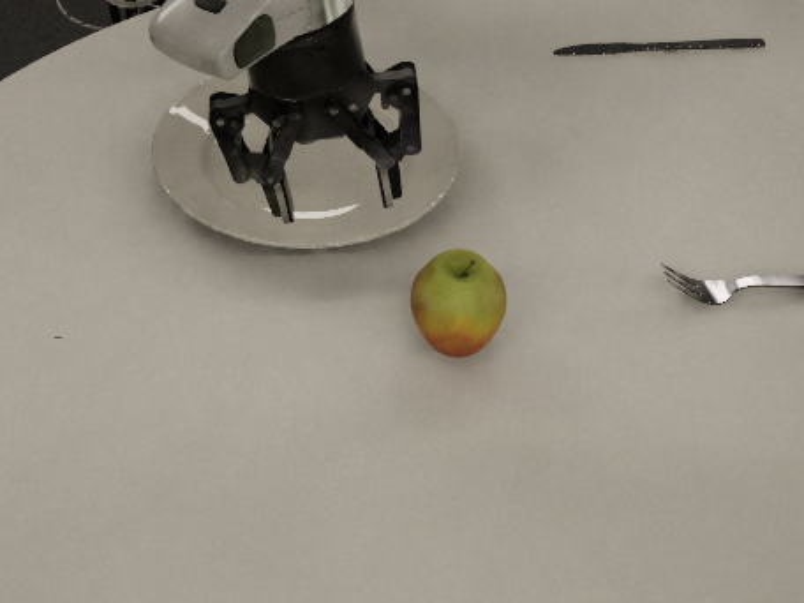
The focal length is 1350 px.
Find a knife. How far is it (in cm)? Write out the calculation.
Position in the image: (591, 48)
Edge pixels: (555, 50), (764, 42)
Size in pixels = √((764 − 555)² + (50 − 42)²) = 209 px
Physical size ≈ 20.2 cm
Distance = focal length × physical size / size in pixels = 1350 × 20.2 / 209 = 130.5 cm
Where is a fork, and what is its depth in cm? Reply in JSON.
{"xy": [713, 293], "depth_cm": 103.2}
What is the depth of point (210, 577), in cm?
84.2
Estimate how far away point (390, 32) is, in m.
1.28
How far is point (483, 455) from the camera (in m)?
0.92
